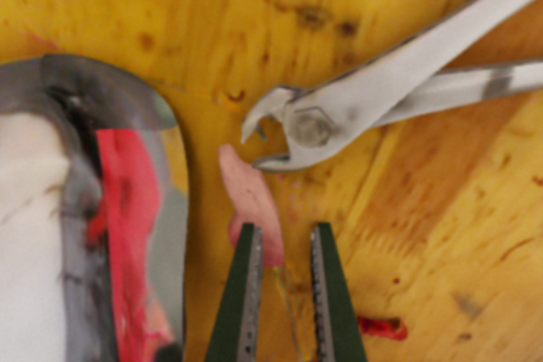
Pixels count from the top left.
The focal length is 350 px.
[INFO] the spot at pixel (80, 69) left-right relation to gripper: left
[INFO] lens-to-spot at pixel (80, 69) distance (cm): 12
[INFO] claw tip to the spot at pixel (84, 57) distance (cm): 10
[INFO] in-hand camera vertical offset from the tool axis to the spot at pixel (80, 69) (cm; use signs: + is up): 7
